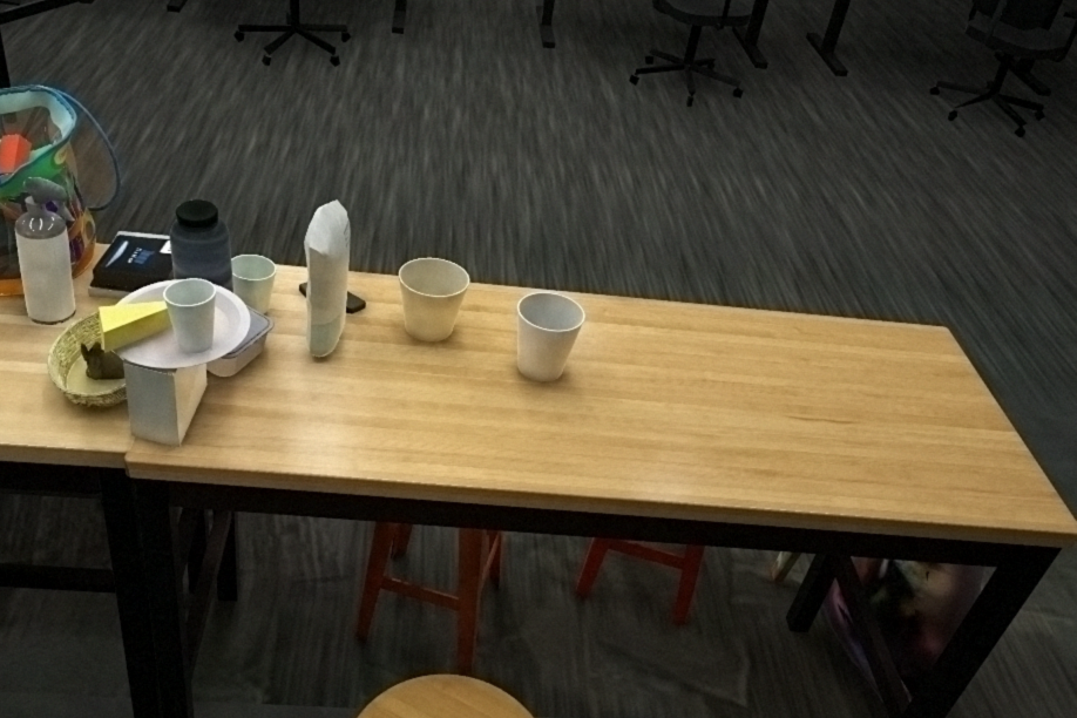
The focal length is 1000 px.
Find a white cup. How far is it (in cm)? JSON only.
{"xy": [542, 351], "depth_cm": 177.7}
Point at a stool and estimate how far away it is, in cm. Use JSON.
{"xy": [471, 559], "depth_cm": 228.1}
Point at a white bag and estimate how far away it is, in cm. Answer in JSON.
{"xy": [327, 307], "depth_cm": 173.8}
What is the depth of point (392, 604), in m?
2.62
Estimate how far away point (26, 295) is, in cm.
176.7
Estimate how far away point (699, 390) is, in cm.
187.0
